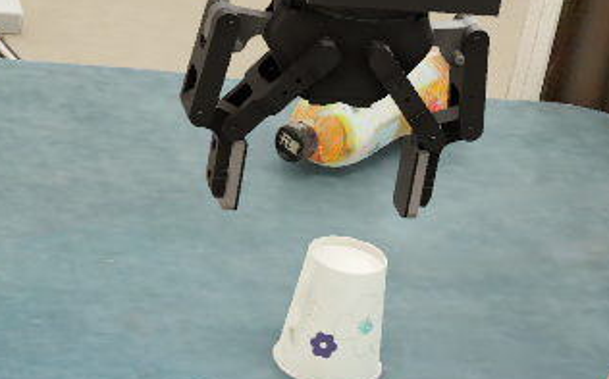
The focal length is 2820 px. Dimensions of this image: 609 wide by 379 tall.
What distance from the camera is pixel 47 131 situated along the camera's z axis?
2176 mm

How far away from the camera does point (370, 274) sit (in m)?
1.86

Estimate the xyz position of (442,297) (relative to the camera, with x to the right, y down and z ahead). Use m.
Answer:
(0.099, 0.078, 2.036)

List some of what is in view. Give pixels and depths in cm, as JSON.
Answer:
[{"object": "white paper cup", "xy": [315, 347], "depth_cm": 187.8}]

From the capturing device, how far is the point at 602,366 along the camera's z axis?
1.98m

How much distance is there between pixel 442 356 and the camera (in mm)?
1953

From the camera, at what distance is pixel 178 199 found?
2108mm

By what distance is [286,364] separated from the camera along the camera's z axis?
74.59 inches

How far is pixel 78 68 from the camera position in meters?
2.30

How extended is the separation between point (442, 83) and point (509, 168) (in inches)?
3.42

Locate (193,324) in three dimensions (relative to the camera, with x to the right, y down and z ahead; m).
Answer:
(-0.076, 0.092, 1.934)

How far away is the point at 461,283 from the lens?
6.763 ft

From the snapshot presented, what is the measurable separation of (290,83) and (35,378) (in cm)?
54.1

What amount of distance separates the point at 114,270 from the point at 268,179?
21.9 cm
